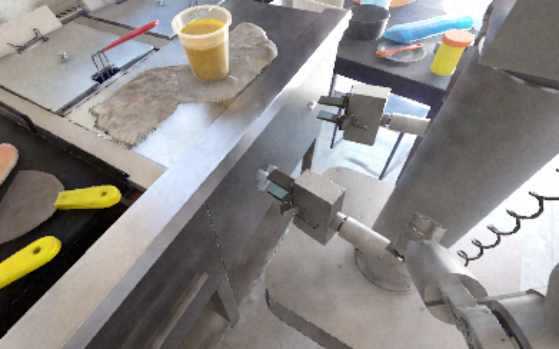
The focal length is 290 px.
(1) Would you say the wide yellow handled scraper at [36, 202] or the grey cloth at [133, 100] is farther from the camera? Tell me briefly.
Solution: That's the grey cloth.
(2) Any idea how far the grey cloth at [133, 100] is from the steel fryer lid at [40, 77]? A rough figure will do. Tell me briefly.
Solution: 27 centimetres
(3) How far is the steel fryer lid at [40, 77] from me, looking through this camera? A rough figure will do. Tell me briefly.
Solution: 60 centimetres.
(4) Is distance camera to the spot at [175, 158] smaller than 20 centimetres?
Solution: nope
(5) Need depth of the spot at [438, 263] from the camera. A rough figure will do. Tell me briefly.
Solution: Looks like 37 centimetres.
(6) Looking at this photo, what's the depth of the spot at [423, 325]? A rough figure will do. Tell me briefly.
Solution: It's 76 centimetres away.
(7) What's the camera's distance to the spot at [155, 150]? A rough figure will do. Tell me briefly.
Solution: Roughly 48 centimetres from the viewpoint.
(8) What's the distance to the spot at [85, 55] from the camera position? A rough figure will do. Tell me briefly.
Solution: The depth is 66 centimetres.
